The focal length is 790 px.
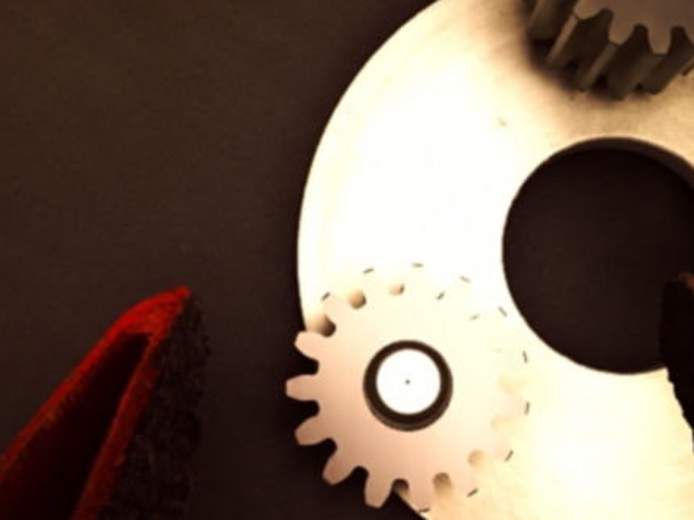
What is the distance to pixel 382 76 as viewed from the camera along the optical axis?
0.171m

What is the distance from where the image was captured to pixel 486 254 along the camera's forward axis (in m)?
0.165

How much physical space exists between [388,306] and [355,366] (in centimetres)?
1.2

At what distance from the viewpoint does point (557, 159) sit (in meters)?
0.176

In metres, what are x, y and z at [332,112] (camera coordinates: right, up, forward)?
(-0.003, 0.033, 0.179)

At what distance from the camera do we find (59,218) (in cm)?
17.7

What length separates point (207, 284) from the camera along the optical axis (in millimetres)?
174

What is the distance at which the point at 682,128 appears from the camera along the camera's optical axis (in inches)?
6.61

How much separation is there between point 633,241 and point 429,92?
56 millimetres

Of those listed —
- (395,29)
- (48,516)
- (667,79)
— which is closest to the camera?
(48,516)

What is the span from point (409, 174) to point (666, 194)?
59mm

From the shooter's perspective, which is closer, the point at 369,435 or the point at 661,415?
the point at 369,435

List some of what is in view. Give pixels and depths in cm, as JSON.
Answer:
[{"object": "metallic planetary gear", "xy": [619, 22], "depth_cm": 14.4}]

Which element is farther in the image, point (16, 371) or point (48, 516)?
point (16, 371)

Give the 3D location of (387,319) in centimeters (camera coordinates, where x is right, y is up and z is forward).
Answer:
(0.7, -1.0, 13.7)

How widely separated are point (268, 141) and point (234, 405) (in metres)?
0.059

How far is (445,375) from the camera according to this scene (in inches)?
5.43

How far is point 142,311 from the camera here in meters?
0.096
